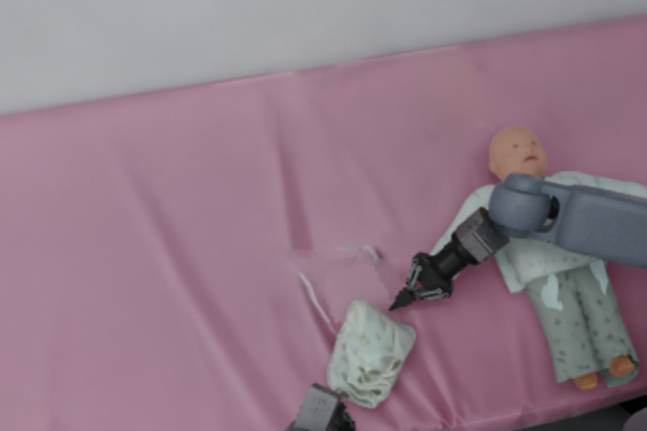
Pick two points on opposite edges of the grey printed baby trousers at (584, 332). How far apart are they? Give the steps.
Real size: about 18.5 cm
Opposite edges: (564, 269), (597, 372)
Size in the image = sqrt((597 - 564)^2 + (372 - 269)^2) = 108 px
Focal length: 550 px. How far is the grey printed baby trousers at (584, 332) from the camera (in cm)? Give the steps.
Depth = focal length * real size / size in the image = 550 * 18.5 / 108 = 94.2 cm
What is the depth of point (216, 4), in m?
1.008
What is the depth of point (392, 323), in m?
0.975
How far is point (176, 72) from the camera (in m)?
1.149
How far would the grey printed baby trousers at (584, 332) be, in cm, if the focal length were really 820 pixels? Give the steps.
Depth = focal length * real size / size in the image = 820 * 18.5 / 108 = 140.5 cm
